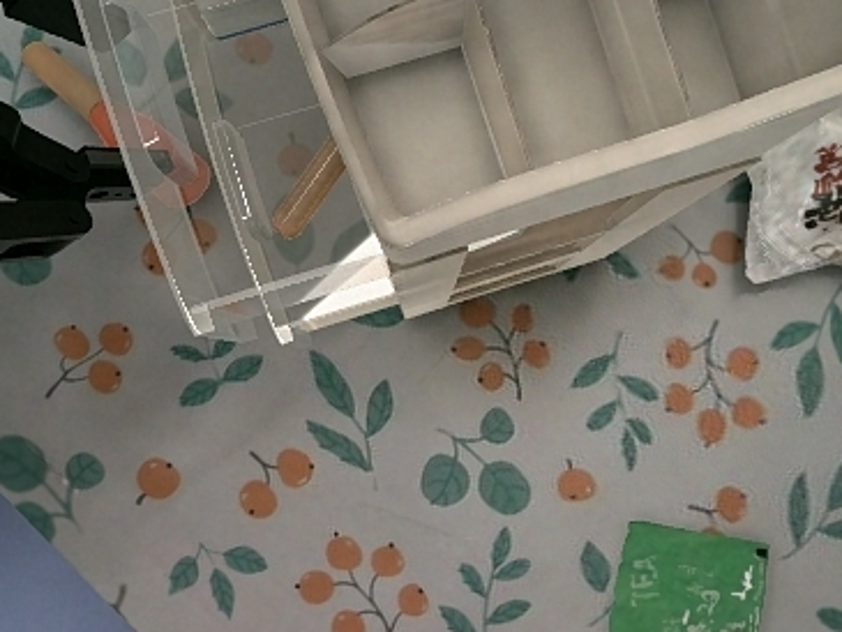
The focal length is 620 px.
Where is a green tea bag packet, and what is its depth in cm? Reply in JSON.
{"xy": [711, 600], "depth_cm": 38.5}
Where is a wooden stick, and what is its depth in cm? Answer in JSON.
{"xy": [307, 190], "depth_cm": 25.1}
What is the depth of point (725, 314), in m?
0.402
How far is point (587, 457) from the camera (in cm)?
39.3
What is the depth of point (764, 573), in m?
0.391
